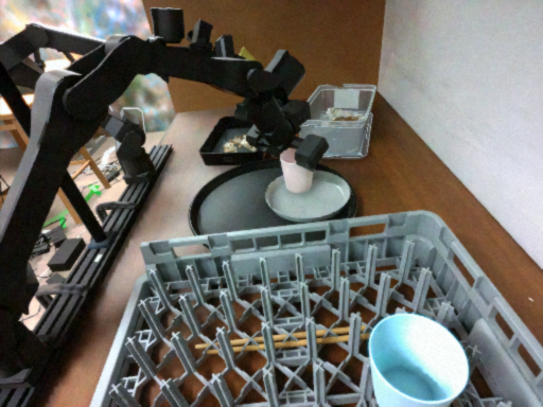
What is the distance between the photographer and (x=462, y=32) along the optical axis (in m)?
0.656

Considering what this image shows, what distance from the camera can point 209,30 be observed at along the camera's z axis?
2.419 ft

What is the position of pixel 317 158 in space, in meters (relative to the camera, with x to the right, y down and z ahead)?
(0.086, -0.084, 0.590)

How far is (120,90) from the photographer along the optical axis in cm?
35.8

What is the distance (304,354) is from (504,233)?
431 mm

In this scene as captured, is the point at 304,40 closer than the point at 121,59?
No

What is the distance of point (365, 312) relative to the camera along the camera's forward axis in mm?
474

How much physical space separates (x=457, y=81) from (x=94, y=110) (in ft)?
2.333

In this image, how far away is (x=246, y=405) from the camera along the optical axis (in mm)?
370

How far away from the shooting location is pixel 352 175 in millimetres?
780

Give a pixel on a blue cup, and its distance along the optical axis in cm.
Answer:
(407, 342), 31.4 cm

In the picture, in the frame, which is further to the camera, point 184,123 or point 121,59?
point 184,123

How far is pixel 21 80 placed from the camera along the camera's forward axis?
0.613 metres

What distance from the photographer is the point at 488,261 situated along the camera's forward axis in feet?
1.727

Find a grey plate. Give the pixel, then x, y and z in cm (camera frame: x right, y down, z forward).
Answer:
(333, 195), at (13.8, -1.8, 70.7)

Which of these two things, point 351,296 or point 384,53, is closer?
point 351,296

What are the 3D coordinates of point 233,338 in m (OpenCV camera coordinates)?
(-0.055, 0.197, 0.461)

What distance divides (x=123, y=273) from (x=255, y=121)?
0.372 metres

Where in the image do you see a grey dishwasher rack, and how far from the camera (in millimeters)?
(360, 253), 539 millimeters

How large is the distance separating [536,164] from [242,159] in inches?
24.30
